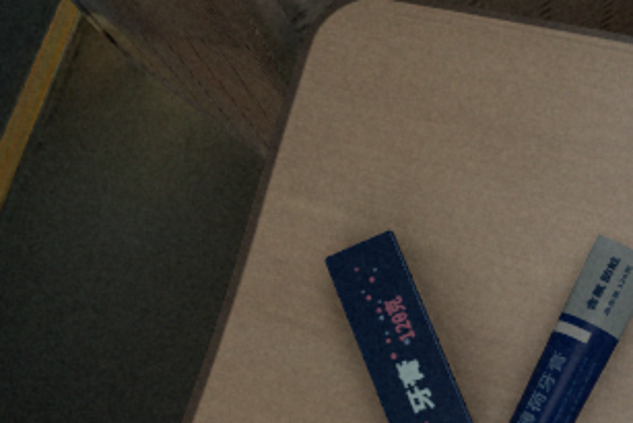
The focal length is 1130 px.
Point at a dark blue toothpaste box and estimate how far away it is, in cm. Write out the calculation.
Position in the image: (386, 327)
Edge pixels: (365, 362), (437, 332)
Size in pixels = √((437 - 365)² + (362 - 332)²) = 78 px
Actual size ≈ 5.0 cm
Distance = focal length × actual size / size in pixels = 1130 × 5.0 / 78 = 72.4 cm
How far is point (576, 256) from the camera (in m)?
0.760
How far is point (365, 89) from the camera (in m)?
0.818
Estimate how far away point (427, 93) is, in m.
0.808
